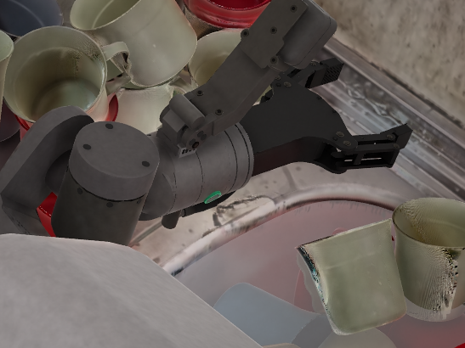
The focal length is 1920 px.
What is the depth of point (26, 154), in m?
1.269
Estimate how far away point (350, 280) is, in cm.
158.0
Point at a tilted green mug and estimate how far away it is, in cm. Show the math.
Position in the image: (366, 286)
Edges: (342, 231), (371, 328)
Span in pixels = sqrt((371 - 342)^2 + (328 - 231)^2) = 101 px
Actual span ≈ 8.4 cm
Depth = focal length * actual span / span in pixels = 1920 * 8.4 / 101 = 159.7 cm
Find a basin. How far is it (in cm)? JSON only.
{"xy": [176, 263], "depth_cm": 161.6}
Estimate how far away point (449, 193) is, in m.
1.680
